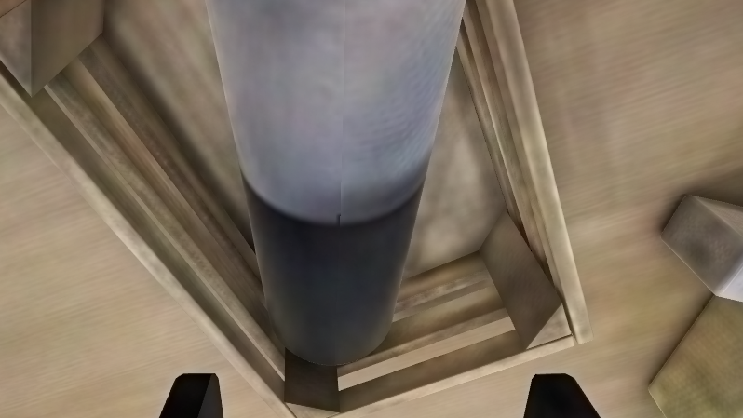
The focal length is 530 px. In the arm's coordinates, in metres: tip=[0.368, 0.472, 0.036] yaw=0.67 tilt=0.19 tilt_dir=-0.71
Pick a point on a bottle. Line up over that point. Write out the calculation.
Bottle: pixel (303, 62)
Where the gripper would land: (355, 270)
Error right in the image ~ -0.011 m
Error up in the image ~ 0.057 m
Image right, in the arm's axes = (cos(yaw), sin(yaw)) = (cos(0.67), sin(0.67)) = (0.784, 0.621)
Image up, in the arm's axes = (-sin(yaw), cos(yaw)) = (-0.621, 0.784)
Move = error right * image right + error up * image up = -0.011 * (0.784, 0.621) + 0.057 * (-0.621, 0.784) = (-0.044, 0.038) m
New position = tip + move = (0.368, 0.472) + (-0.044, 0.038) = (0.324, 0.510) m
Distance to move = sqrt((-0.044)**2 + 0.038**2) = 0.058 m
Lined up to begin with (within 0.02 m)? 0.058 >= 0.02, so no
